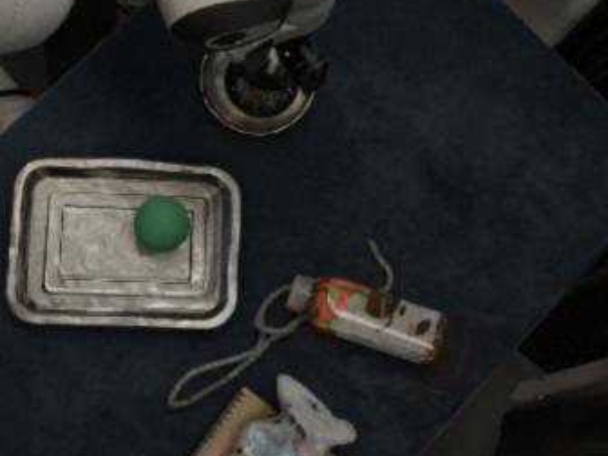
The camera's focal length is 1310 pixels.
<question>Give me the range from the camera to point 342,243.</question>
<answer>1.53 m</answer>
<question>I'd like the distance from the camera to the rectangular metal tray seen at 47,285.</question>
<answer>1.47 m</answer>
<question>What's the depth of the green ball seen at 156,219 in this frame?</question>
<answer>1.44 m</answer>
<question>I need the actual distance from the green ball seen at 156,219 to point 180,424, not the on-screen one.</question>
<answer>0.23 m</answer>
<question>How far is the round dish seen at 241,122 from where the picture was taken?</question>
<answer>1.54 m</answer>
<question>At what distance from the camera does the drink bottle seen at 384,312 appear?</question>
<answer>1.46 m</answer>
